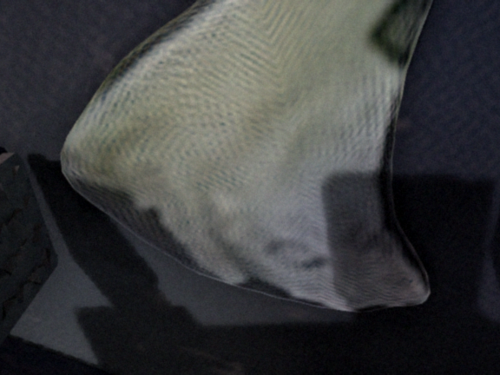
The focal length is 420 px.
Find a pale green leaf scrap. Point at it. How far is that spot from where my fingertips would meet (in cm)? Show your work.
Where the fingertips would meet: at (281, 203), depth ≈ 7.1 cm
Pale green leaf scrap: at (228, 104), depth ≈ 6.2 cm
Ahead = object depth − fingertip depth = 6.2 − 7.1 = -0.9 cm
Right of the fingertips ≈ -0.8 cm
Down from the fingertips ≈ -1.5 cm
Distance = √(ahead² + right² + down²) = √((-0.9)² + (-0.8)² + (-1.5)²) = 1.9 cm
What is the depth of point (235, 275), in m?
0.09
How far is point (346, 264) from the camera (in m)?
0.08
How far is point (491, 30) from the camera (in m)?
0.06
